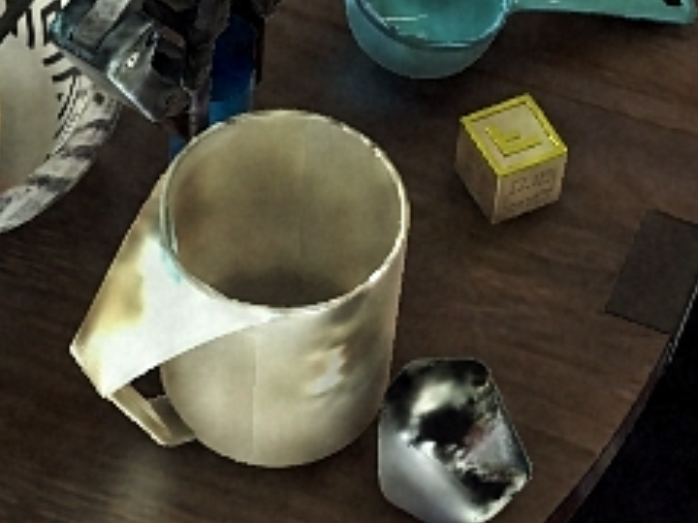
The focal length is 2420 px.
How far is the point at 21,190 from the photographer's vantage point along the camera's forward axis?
83.7 centimetres

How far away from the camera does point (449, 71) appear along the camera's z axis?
0.903 metres

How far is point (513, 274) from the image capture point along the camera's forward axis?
0.875m

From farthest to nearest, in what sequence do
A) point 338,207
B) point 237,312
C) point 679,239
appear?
point 679,239
point 338,207
point 237,312

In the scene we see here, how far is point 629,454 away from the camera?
2013mm

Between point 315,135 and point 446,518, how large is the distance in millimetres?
134

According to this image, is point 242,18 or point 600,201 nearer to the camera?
point 242,18

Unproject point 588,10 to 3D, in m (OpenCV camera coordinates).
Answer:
(0.092, -0.096, 0.920)

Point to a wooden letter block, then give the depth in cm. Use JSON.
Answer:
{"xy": [522, 155], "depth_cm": 86.7}

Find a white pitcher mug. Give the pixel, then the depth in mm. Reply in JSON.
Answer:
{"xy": [295, 257], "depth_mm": 847}

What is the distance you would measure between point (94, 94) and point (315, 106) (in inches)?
3.69

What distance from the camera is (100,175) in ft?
2.915

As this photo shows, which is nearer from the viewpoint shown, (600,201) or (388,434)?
(388,434)

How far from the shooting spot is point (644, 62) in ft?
3.061

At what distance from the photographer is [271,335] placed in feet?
2.455

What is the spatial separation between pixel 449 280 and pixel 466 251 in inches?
0.57

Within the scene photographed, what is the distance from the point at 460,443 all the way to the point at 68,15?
184 millimetres

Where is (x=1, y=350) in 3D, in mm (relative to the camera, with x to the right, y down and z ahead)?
(-121, 31, 845)

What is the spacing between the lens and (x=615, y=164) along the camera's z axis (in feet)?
2.969
